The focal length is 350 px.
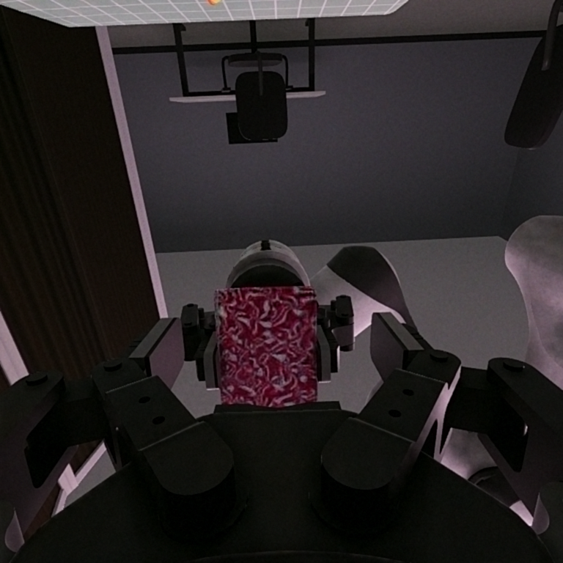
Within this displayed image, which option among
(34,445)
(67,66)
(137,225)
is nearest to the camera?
(34,445)

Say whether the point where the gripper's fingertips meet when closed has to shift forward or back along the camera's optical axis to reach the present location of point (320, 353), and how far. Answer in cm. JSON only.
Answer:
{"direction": "forward", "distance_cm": 3.6}

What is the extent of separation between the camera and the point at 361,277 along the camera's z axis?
411mm

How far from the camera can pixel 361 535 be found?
0.053 metres

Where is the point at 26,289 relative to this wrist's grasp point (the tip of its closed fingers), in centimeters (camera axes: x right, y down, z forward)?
(-54.6, -0.4, 59.7)

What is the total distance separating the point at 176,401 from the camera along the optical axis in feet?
0.254

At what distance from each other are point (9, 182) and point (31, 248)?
138 millimetres

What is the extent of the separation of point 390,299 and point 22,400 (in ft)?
1.265

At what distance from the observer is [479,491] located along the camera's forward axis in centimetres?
6.1

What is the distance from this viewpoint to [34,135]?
74.6cm

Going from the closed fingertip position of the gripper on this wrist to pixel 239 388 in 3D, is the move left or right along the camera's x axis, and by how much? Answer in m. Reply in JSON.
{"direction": "left", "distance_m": 0.022}

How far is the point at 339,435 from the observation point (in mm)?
62

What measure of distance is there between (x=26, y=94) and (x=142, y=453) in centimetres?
92.7

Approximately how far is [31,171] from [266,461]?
2.952 feet

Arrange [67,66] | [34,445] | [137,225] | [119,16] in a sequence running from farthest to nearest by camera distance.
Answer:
1. [137,225]
2. [67,66]
3. [119,16]
4. [34,445]

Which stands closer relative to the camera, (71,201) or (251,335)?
(251,335)

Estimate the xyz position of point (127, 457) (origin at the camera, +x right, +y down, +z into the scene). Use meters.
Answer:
(-0.037, 0.042, 0.084)

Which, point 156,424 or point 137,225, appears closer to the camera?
point 156,424

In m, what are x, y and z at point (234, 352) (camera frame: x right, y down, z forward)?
(-0.027, 0.040, 0.199)

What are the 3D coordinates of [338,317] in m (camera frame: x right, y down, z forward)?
(0.038, 0.024, 0.236)

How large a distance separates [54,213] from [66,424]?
2.849 ft

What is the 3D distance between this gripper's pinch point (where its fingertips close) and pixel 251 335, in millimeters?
48

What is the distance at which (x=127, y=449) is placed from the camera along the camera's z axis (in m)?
0.083

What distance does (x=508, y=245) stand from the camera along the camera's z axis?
51.6cm

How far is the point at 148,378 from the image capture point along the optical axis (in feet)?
0.285
